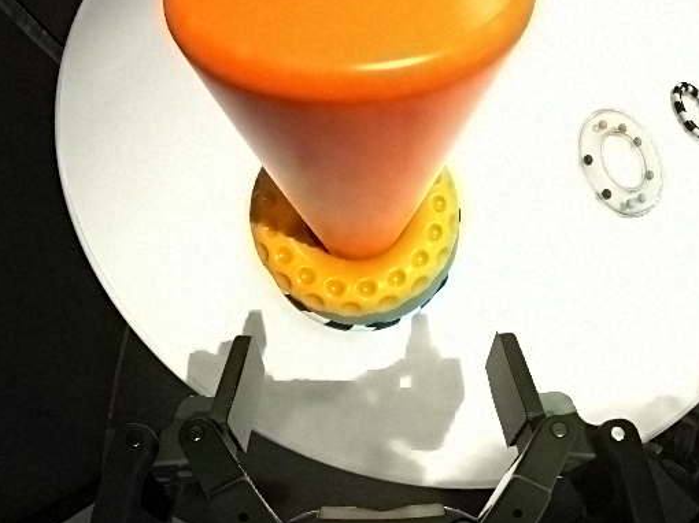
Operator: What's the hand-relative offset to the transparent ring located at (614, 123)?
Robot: right: 6.8 in, then up: 2.4 in, then forward: 4.7 in
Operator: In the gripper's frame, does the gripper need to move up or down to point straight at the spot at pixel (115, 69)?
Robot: up
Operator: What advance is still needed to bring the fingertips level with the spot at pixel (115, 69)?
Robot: ~6.9 in
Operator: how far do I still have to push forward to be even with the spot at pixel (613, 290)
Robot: ~2.4 in
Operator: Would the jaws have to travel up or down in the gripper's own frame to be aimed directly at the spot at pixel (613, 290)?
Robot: down
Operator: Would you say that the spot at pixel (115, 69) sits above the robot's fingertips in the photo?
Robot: yes
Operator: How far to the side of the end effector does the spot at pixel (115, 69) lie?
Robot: left: 8.6 in
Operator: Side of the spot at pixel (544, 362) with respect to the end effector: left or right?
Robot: right
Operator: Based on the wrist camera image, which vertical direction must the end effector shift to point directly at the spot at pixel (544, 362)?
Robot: down
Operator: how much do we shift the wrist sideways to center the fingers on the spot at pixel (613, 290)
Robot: right: 6.6 in
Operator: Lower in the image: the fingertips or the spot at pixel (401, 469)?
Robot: the spot at pixel (401, 469)
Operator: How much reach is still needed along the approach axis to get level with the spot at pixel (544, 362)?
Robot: ~1.3 in
